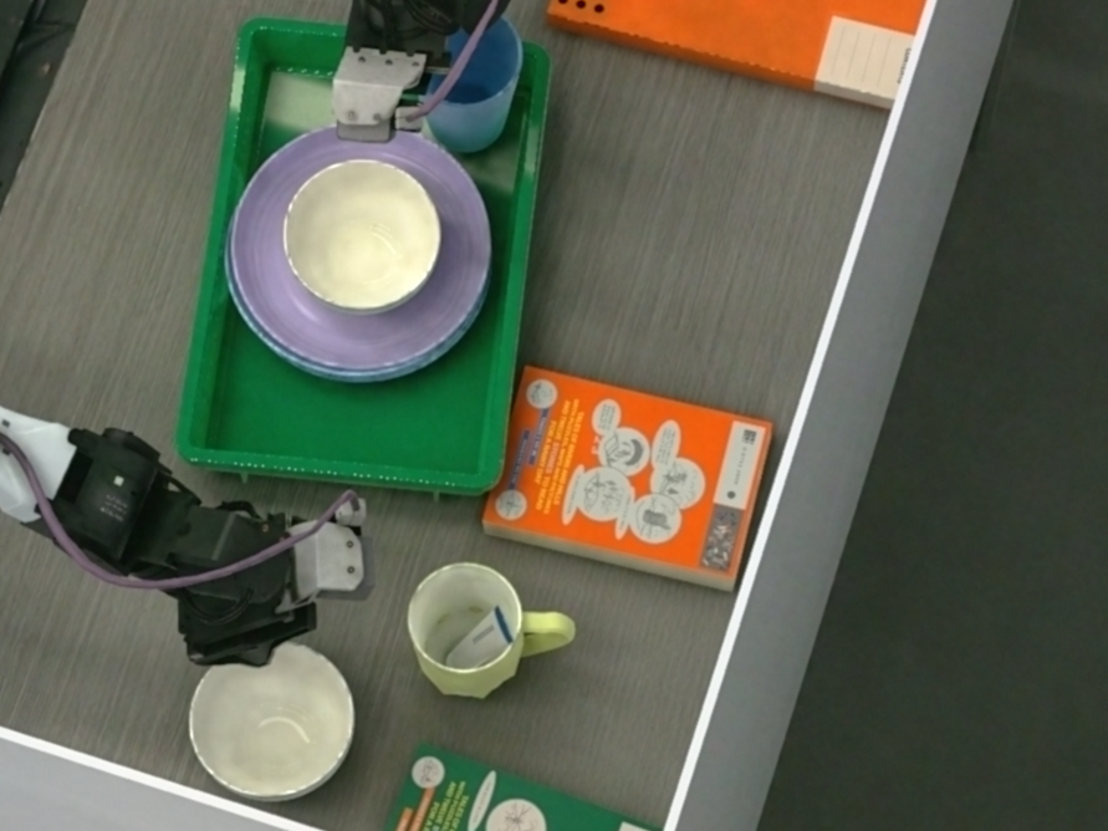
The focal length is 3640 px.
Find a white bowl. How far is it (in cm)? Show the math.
Pixel: (272, 725)
Edge pixels: (195, 751), (351, 699)
Size in pixels = √((351 − 195)² + (751 − 699)²) = 164 px
Actual size ≈ 12.0 cm
Distance from the camera = focal length × actual size ÷ size in pixels = 3640 × 12.0 ÷ 164 = 266.3 cm
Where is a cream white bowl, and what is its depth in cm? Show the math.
Pixel: (352, 224)
Edge pixels: (307, 291), (416, 181)
Size in pixels = √((416 − 307)² + (291 − 181)²) = 155 px
Actual size ≈ 12.1 cm
Distance from the camera = focal length × actual size ÷ size in pixels = 3640 × 12.1 ÷ 155 = 284.2 cm
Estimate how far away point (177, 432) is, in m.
2.741
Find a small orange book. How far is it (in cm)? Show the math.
Pixel: (690, 514)
Edge pixels: (607, 562), (647, 394)
Size in pixels = √((647 − 607)² + (562 − 394)²) = 173 px
Actual size ≈ 13.4 cm
Distance from the camera = focal length × actual size ÷ size in pixels = 3640 × 13.4 ÷ 173 = 281.9 cm
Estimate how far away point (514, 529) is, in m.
2.755
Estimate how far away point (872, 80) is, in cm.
289.6
